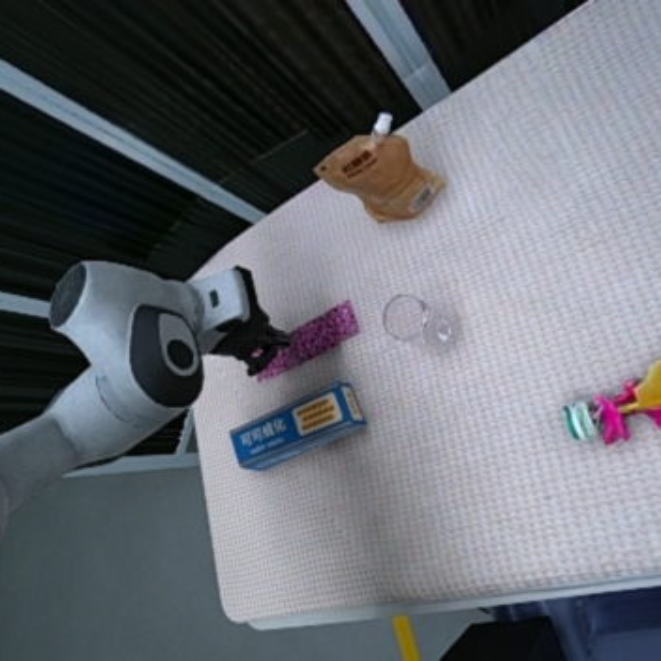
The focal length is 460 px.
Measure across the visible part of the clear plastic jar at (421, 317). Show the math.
Actual size: about 5.3 cm
Opposite edges: (409, 344), (429, 303)
Size in the image = sqrt((429 - 409)^2 + (344 - 303)^2) = 46 px
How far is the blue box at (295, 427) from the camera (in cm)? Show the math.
Actual size: about 7.3 cm
Opposite edges: (286, 406), (307, 452)
Size in the image = sqrt((307 - 286)^2 + (452 - 406)^2) = 51 px
Depth = focal length * actual size / size in the image = 460 * 7.3 / 51 = 65.8 cm
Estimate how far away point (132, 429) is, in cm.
45.7
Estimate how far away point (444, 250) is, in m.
0.632
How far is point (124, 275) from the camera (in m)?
0.474
